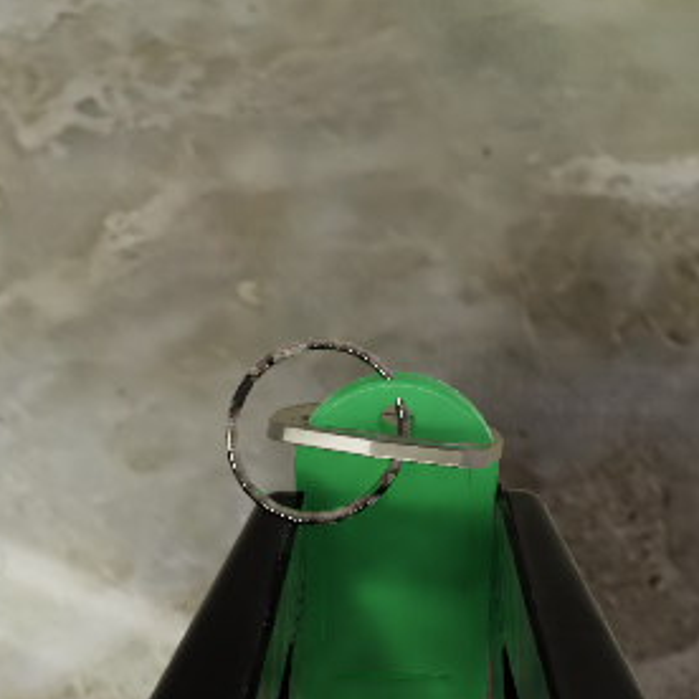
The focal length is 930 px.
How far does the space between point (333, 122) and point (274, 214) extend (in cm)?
1.9

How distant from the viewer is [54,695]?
0.537 feet

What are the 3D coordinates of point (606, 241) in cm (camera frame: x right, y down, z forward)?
(4.5, -1.9, 15.7)

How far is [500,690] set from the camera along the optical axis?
100 millimetres

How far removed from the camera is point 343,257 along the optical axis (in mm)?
158

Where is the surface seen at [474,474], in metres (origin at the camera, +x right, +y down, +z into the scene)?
(0.014, 0.013, 0.102)

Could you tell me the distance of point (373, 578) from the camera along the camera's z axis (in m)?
0.108

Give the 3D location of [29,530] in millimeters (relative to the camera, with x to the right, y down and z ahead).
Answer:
(-52, 29, 162)

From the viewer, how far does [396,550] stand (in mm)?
106

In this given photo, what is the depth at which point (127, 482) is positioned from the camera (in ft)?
0.529

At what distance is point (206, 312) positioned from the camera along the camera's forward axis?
0.160 m

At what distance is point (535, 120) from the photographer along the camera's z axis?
15.6 cm

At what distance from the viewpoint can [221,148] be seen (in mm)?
158

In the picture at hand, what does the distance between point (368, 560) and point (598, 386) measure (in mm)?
67
